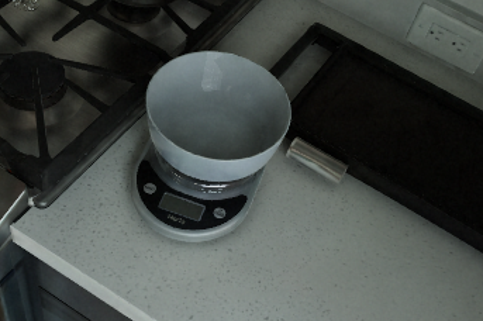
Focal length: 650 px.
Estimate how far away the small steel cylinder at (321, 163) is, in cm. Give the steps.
True size ≈ 8.1 cm
Edge pixels: (290, 145), (343, 176)
Apparent size = √((343 - 290)² + (176 - 145)²) = 61 px
Distance from the camera = focal length × true size / apparent size = 650 × 8.1 / 61 = 86.3 cm
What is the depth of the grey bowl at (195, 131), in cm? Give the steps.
True size ≈ 18.0 cm
Edge pixels: (146, 116), (291, 116)
Apparent size = 291 - 146 = 145 px
Distance from the camera = focal length × true size / apparent size = 650 × 18.0 / 145 = 80.7 cm
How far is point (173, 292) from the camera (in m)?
0.739
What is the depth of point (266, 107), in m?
0.860
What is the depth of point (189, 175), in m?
0.772
